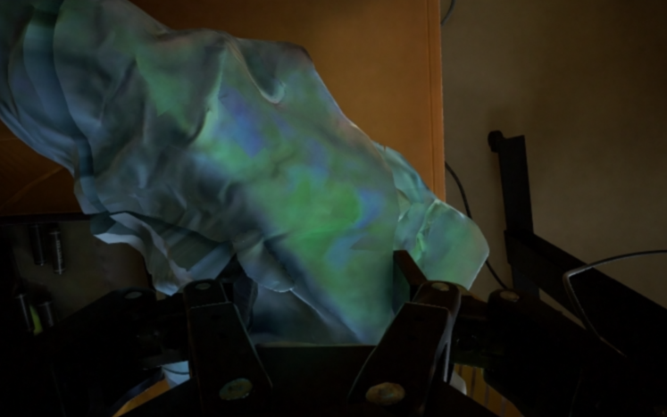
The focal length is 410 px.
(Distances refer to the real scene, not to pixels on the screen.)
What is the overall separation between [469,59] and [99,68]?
1145 mm

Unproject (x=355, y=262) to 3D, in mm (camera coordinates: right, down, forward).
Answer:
(8, 20, 152)

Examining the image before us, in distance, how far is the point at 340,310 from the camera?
0.15 meters

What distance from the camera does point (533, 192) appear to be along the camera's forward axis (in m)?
1.23

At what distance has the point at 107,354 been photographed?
0.358 ft

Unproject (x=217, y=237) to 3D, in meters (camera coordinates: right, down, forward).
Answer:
(-0.044, 0.011, 0.154)

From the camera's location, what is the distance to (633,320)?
70.4cm

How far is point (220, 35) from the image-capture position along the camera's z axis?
18.2 centimetres

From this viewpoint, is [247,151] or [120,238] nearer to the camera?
[247,151]

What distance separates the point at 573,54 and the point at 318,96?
3.942 feet

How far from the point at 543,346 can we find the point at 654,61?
1431mm

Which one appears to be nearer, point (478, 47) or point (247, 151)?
point (247, 151)

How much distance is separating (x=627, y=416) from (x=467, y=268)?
0.19 metres

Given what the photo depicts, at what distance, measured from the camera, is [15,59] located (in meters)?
0.15

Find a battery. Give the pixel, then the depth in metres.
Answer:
(26, 326), 0.417 metres

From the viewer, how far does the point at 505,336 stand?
111 mm

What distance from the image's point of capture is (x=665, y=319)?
2.173 feet

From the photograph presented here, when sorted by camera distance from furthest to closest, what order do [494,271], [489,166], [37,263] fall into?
[494,271] → [489,166] → [37,263]
